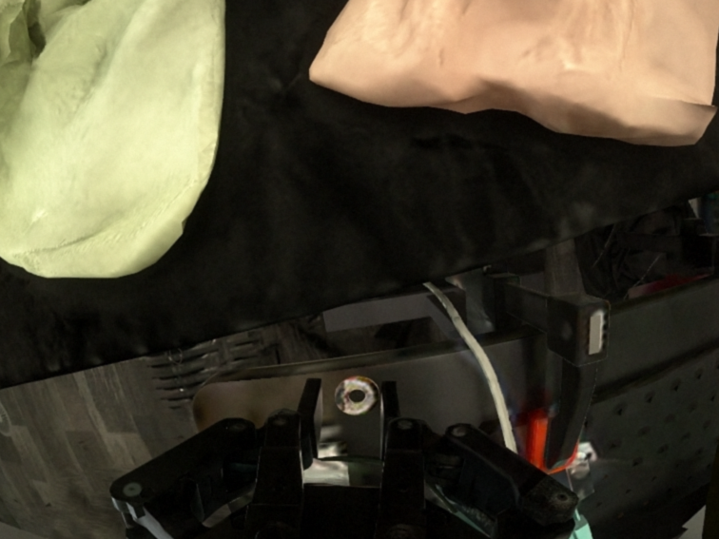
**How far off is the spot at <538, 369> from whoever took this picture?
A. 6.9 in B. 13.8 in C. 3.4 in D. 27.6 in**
A. 6.9 in

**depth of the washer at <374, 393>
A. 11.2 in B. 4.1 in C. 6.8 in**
C. 6.8 in

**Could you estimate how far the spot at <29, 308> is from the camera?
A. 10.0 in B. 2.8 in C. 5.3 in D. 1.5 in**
C. 5.3 in

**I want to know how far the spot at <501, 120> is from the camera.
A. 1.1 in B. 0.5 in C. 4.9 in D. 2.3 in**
C. 4.9 in

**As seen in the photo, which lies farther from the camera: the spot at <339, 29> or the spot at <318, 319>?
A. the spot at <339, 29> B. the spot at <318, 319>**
B. the spot at <318, 319>

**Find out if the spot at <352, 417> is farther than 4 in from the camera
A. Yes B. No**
A. Yes

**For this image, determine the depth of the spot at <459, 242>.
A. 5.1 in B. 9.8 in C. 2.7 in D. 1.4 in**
A. 5.1 in

